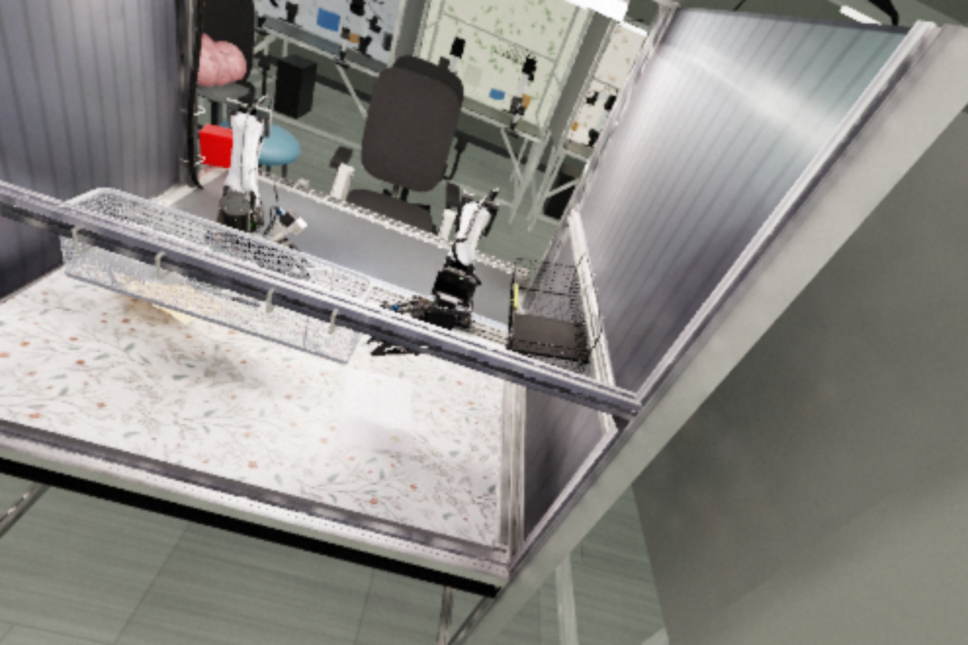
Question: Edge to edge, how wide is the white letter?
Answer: around 158 millimetres

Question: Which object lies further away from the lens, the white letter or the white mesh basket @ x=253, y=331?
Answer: the white letter

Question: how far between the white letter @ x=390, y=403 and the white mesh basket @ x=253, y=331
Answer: around 514 millimetres

